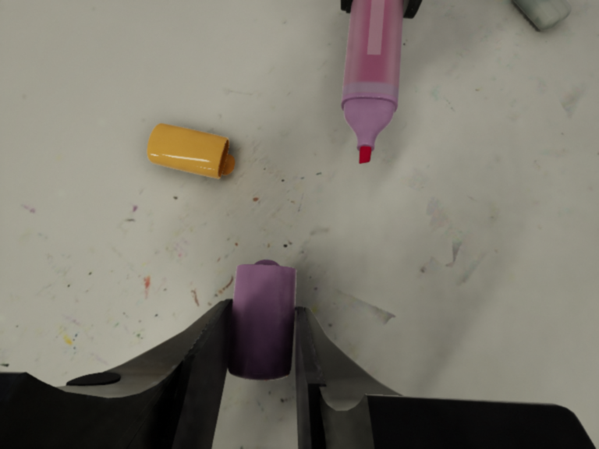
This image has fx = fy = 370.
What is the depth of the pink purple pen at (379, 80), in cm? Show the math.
Actual span ≈ 2.3 cm
Edge pixels: (343, 79), (399, 82)
Apparent span = sqrt((399 - 343)^2 + (82 - 79)^2) = 56 px
Depth = focal length * actual span / apparent span = 370 * 2.3 / 56 = 15.2 cm
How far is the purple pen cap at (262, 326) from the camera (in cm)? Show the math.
Actual span ≈ 4.8 cm
Edge pixels: (258, 381), (267, 259)
Apparent span = sqrt((267 - 258)^2 + (381 - 259)^2) = 122 px
Depth = focal length * actual span / apparent span = 370 * 4.8 / 122 = 14.6 cm
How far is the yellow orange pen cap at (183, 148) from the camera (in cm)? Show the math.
Actual span ≈ 4.7 cm
Edge pixels: (148, 141), (234, 160)
Apparent span = sqrt((234 - 148)^2 + (160 - 141)^2) = 88 px
Depth = focal length * actual span / apparent span = 370 * 4.7 / 88 = 19.8 cm
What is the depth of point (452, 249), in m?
0.21
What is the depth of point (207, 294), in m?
0.20
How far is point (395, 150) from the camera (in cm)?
22.4
